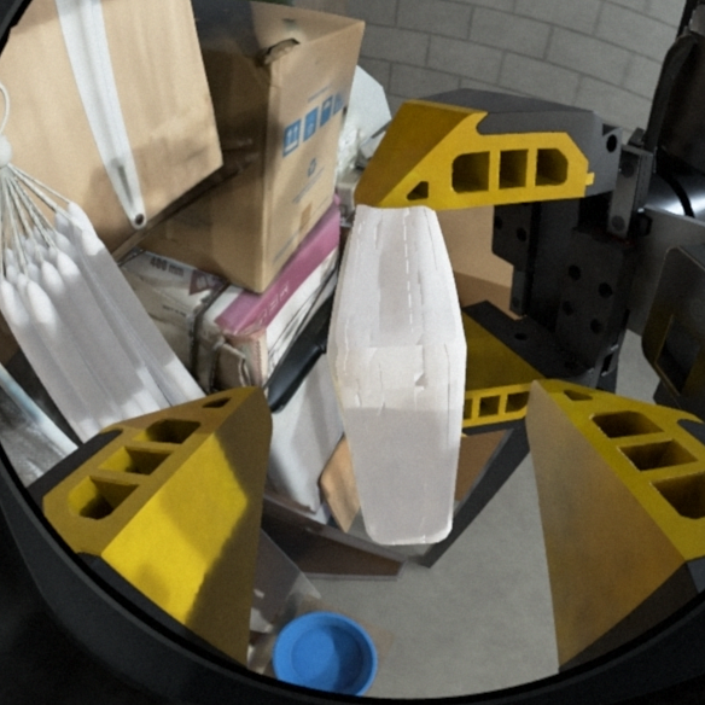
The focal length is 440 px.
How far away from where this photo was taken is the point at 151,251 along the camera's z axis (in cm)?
68.2

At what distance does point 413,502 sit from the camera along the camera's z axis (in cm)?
9.6

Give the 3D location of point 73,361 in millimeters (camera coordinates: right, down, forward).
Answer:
(-114, 5, 154)

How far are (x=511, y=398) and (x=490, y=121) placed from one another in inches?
4.25

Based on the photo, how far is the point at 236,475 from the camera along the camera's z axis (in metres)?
0.086

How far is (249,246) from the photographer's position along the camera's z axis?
0.603 m

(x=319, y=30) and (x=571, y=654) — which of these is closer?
(x=571, y=654)

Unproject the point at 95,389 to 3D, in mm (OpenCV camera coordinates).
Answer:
(-114, 17, 172)

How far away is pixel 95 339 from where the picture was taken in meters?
0.165

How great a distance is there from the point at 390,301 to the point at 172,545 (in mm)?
55

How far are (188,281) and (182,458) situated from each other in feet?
2.174

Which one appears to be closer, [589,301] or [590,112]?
[590,112]

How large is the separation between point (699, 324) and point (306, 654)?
1.039m

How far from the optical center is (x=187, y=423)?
0.273 feet

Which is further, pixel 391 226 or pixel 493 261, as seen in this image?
pixel 493 261

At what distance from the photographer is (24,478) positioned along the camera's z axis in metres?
0.229

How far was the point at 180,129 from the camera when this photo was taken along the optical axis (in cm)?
24.5

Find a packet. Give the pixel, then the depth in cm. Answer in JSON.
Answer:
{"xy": [388, 302], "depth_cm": 7.5}
